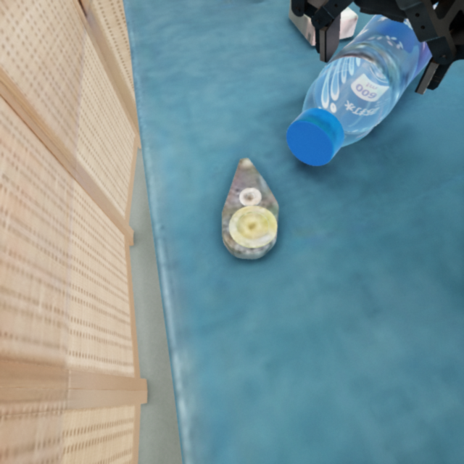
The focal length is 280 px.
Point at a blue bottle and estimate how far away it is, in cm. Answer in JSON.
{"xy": [310, 128], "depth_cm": 20.2}
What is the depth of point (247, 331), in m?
0.185
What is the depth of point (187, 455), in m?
0.156
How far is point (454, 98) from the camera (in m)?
0.277
